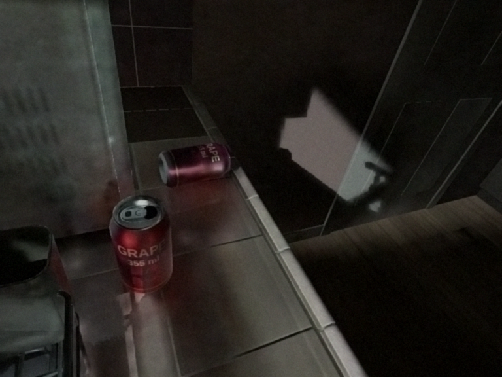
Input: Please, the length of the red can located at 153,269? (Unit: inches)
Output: 5.0in
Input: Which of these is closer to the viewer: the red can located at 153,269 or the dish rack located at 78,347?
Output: the dish rack
